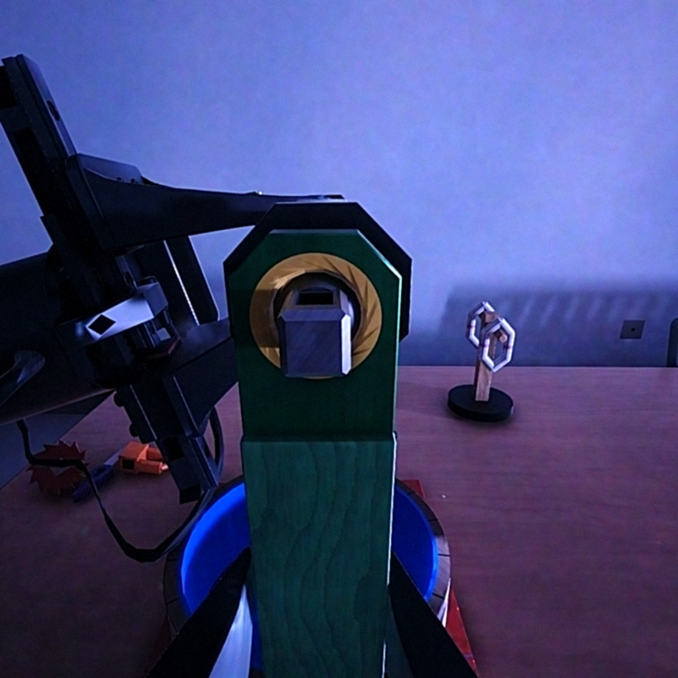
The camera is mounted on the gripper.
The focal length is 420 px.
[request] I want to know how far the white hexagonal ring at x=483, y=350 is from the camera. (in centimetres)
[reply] Around 35.8cm
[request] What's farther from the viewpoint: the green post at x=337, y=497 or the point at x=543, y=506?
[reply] The point at x=543, y=506
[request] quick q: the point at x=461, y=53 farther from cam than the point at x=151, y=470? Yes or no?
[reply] Yes
